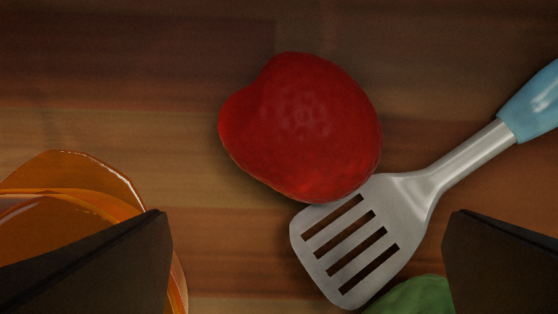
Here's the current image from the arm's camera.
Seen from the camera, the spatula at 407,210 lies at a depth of 18.3 centimeters.
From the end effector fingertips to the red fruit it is 4.0 centimeters.
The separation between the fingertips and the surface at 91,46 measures 10.9 centimeters.
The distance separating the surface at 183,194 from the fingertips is 8.4 centimeters.
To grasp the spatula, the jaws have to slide right.
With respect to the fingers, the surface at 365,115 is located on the right.
